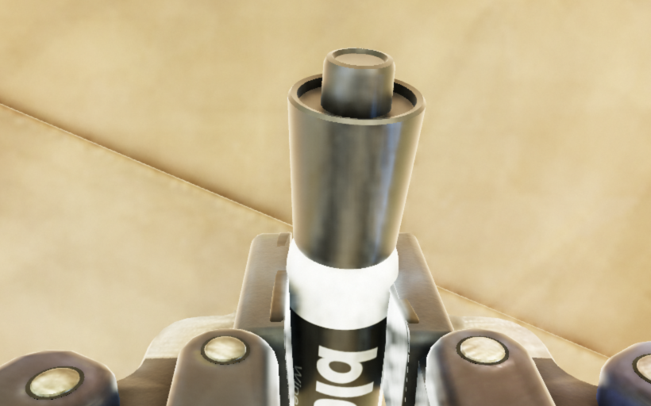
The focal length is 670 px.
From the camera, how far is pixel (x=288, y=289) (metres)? It's roughly 0.099 metres from the lens.
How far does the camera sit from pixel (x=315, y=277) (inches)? I'd say 3.7 inches.
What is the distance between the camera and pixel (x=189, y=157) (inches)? 6.7 inches from the camera.
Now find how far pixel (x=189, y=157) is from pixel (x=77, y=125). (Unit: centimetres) Somewhere around 2.9 centimetres.
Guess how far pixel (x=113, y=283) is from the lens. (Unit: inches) It's about 6.9 inches away.
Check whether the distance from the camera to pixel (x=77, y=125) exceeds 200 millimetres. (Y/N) N
